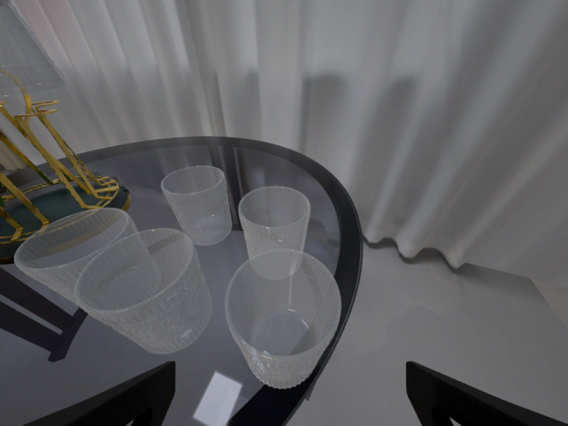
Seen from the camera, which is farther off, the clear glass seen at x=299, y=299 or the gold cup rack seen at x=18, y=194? gold cup rack
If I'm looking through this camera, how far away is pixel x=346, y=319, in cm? 21.1
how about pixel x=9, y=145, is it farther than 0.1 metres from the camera Yes
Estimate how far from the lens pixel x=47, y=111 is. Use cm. 23.5
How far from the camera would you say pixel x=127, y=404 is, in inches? 2.3
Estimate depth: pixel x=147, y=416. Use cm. 6.8
